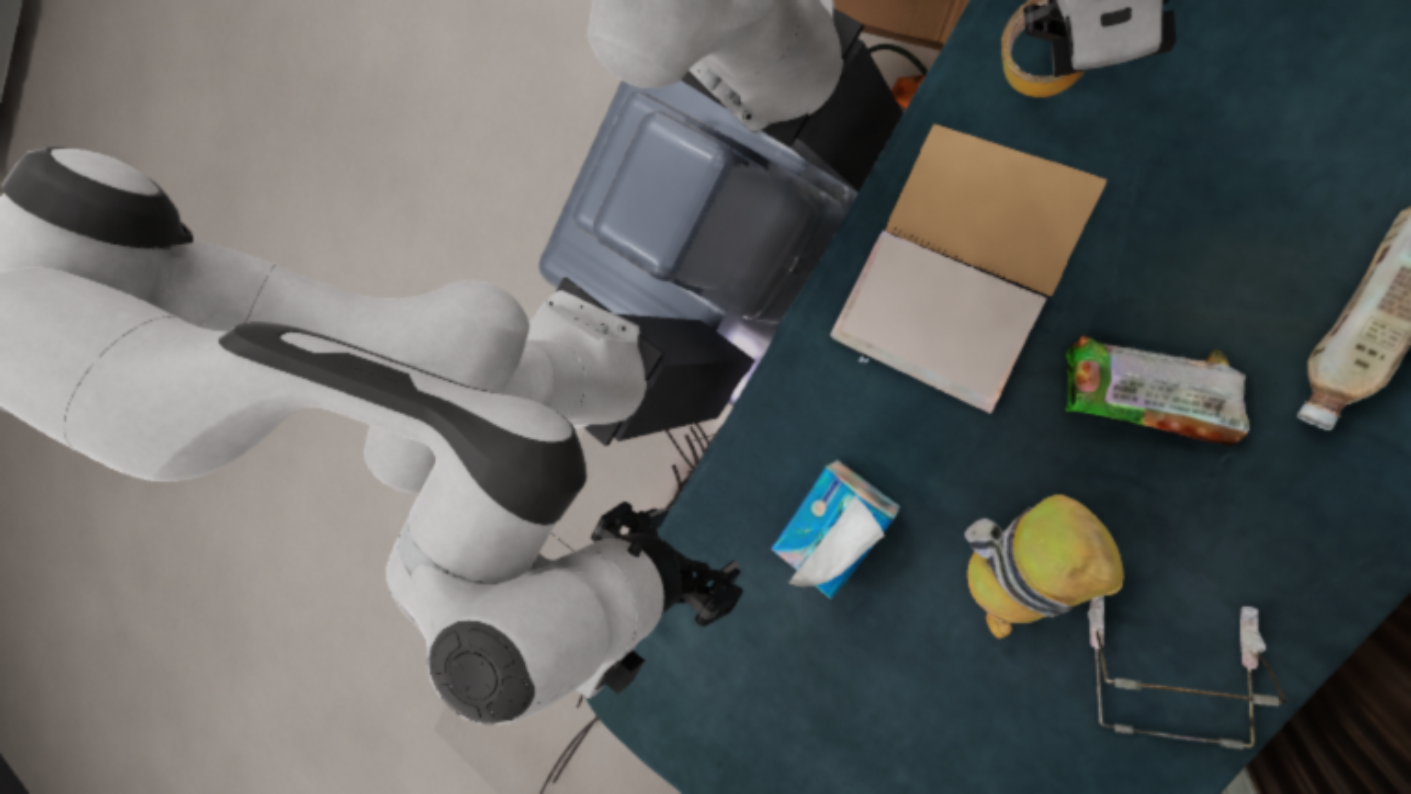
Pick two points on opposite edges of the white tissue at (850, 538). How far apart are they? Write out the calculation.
Real size ≈ 10.9 cm
Edges: (815, 585), (870, 513)
Size in the image = √((870 − 815)² + (585 − 513)²) = 91 px
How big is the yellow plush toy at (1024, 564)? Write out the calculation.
Real size ≈ 16.0 cm
Edges: (970, 586), (1109, 532)
Size in the image = √((1109 − 970)² + (586 − 532)²) = 149 px
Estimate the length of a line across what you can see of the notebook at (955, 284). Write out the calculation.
Real size ≈ 29.1 cm
Edges: (911, 376), (1020, 152)
Size in the image = √((1020 − 911)² + (376 − 152)²) = 249 px
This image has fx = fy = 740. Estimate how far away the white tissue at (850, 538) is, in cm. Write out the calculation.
Distance = focal length × real size / size in the image = 740 × 10.9 / 91 = 88.6 cm
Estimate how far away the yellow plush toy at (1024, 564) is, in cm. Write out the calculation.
Distance = focal length × real size / size in the image = 740 × 16.0 / 149 = 79.5 cm
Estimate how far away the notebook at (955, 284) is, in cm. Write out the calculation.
Distance = focal length × real size / size in the image = 740 × 29.1 / 249 = 86.5 cm
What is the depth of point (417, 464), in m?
0.787
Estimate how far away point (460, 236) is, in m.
2.145
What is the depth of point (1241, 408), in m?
0.790
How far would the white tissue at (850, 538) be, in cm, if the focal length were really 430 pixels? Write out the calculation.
Distance = focal length × real size / size in the image = 430 × 10.9 / 91 = 51.5 cm
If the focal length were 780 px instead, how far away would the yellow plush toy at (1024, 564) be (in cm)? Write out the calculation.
Distance = focal length × real size / size in the image = 780 × 16.0 / 149 = 83.8 cm
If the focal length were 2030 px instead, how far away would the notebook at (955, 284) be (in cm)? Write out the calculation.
Distance = focal length × real size / size in the image = 2030 × 29.1 / 249 = 237.2 cm
